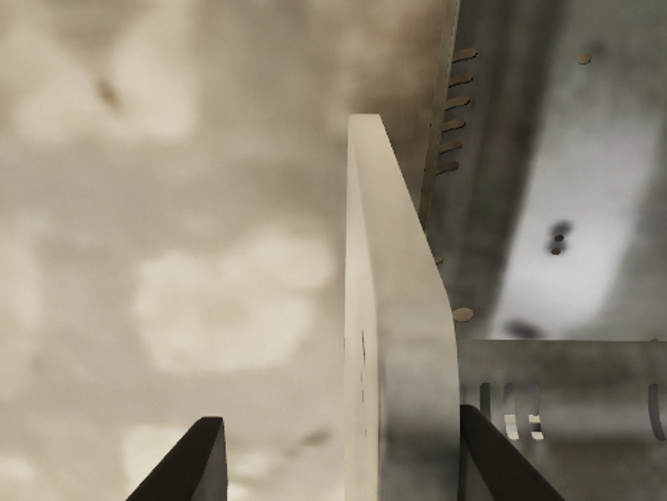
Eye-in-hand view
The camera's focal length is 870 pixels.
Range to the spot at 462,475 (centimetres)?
Depth: 10.0 cm.
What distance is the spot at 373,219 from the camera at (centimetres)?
I'd say 14.1 cm.
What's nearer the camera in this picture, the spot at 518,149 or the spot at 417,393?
Closer: the spot at 417,393
